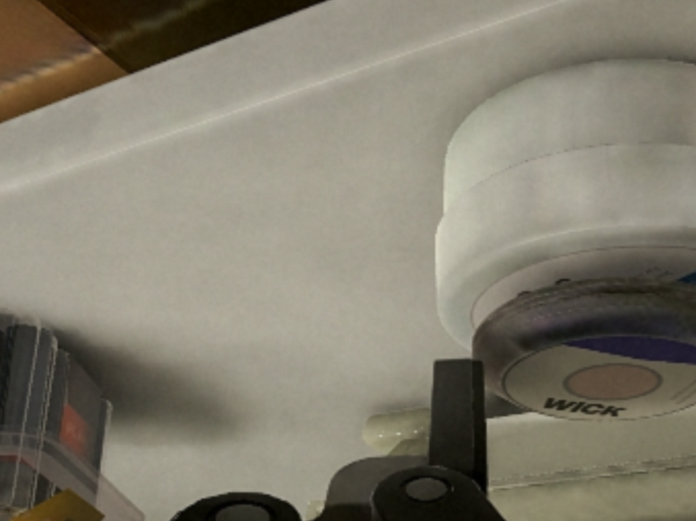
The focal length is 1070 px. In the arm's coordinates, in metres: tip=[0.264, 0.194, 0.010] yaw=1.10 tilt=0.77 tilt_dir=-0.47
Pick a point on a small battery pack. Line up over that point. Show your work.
Small battery pack: pixel (5, 444)
Where the gripper would land: (651, 386)
Offset right in the image ≈ -0.120 m
Offset up in the image ≈ -0.049 m
Image right, in the arm's axes = (cos(yaw), sin(yaw)) = (cos(1.10), sin(1.10)) = (0.454, 0.891)
Image up, in the arm's axes = (-sin(yaw), cos(yaw)) = (-0.891, 0.454)
Move = offset right × image right + offset up × image up = -0.120 × (0.454, 0.891) + (-0.049) × (-0.891, 0.454) = (-0.011, -0.129) m
Target = tip + move = (0.264, 0.194) + (-0.011, -0.129) = (0.253, 0.065) m
Length of the move = √((-0.011)² + (-0.129)²) = 0.129 m
Lined up before the move (within 0.02 m)? 0.129 ≥ 0.02, so no
